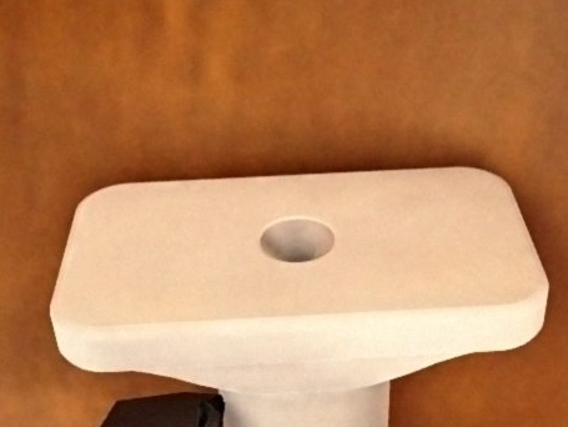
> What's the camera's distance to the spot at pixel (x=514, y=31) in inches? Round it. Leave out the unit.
4
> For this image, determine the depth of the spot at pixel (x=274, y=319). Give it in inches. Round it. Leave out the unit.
3
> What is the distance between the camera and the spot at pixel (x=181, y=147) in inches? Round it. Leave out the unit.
4
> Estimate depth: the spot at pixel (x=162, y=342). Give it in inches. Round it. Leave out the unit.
3
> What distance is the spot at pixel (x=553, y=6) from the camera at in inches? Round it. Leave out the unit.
4
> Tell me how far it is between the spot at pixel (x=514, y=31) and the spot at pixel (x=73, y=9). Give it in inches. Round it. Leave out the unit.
2
